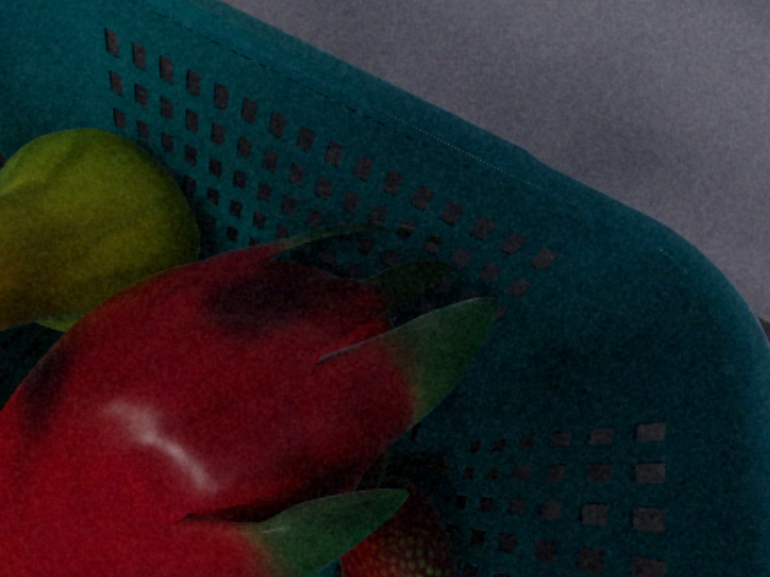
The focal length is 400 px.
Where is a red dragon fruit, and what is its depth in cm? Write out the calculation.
Pixel: (199, 487)
Edge pixels: (67, 332), (368, 535)
Apparent size = sqrt((368 - 67)**2 + (535 - 332)**2) = 363 px
Actual size ~ 7.9 cm
Distance = focal length * actual size / apparent size = 400 * 7.9 / 363 = 8.7 cm
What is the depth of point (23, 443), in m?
0.083
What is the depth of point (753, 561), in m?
0.072
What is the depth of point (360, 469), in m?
0.103
